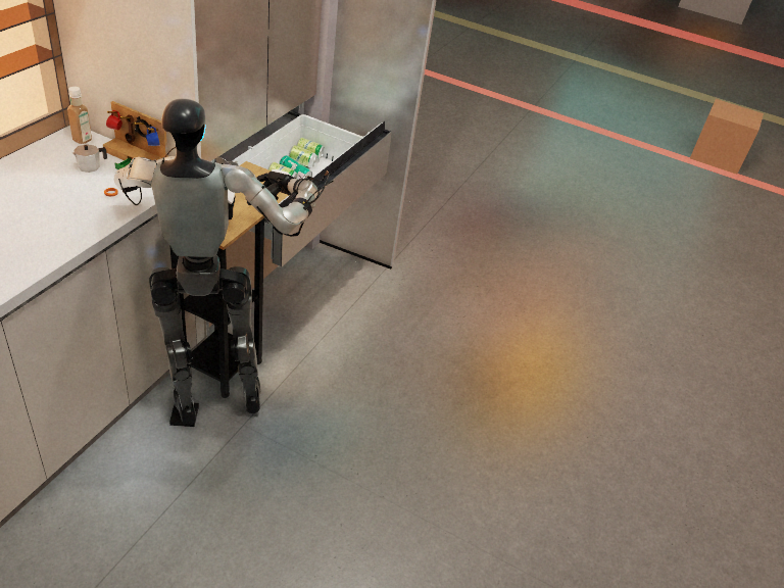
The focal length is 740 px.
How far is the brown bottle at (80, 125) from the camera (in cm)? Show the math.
Physical span ≈ 17.7 cm
Edge pixels: (75, 96), (83, 143)
Span in the image = sqrt((83 - 75)^2 + (143 - 96)^2) = 48 px
Depth = focal length * physical span / span in the image = 740 * 17.7 / 48 = 272.9 cm
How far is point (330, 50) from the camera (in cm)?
314.4
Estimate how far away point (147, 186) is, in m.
2.190
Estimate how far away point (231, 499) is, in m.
2.638
